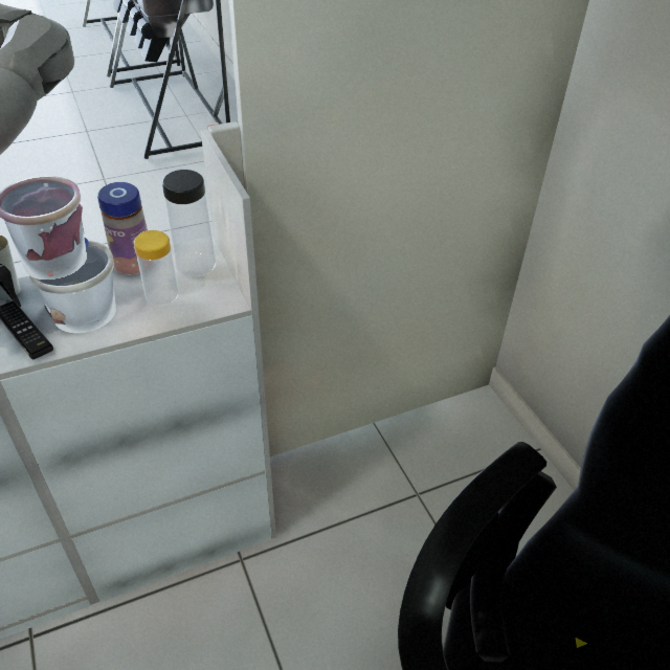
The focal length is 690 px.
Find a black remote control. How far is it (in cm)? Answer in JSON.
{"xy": [39, 341], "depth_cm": 130.2}
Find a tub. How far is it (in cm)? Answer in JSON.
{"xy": [69, 303], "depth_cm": 128.2}
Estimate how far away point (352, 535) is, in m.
2.017
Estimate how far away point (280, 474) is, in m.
2.172
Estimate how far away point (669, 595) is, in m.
1.123
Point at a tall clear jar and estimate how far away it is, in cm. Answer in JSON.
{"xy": [185, 231], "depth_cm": 139.8}
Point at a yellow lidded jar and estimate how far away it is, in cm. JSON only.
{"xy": [151, 272], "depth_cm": 134.8}
